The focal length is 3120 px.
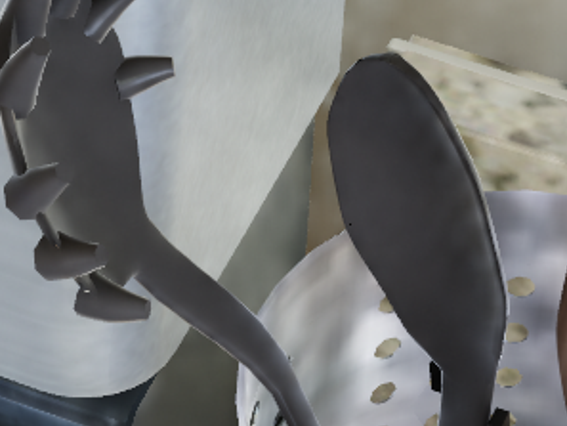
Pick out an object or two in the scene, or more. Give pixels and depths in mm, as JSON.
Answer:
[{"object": "dark utensil", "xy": [60, 130], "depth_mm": 579}, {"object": "black serving spoon", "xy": [407, 214], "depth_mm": 653}]

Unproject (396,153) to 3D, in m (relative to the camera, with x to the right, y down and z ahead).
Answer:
(0.023, -0.012, 0.643)

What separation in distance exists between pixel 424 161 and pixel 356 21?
0.672 ft

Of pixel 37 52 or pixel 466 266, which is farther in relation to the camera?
pixel 466 266

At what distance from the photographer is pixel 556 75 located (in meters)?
0.823

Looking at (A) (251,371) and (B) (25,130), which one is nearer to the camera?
(B) (25,130)

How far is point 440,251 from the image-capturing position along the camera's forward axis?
0.652 m

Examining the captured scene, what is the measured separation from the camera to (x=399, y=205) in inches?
25.67

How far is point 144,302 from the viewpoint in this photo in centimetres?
56.6

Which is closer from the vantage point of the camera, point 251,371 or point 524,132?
point 251,371

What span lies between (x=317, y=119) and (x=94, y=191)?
28.5 cm

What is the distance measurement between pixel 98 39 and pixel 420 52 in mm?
251

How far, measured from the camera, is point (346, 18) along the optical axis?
0.839 m

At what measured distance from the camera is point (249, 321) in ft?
2.064

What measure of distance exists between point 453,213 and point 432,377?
4.8 centimetres

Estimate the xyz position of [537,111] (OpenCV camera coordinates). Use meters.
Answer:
(0.066, -0.026, 0.812)

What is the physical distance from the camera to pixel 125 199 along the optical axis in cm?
59.6

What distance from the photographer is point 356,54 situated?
84.6 centimetres
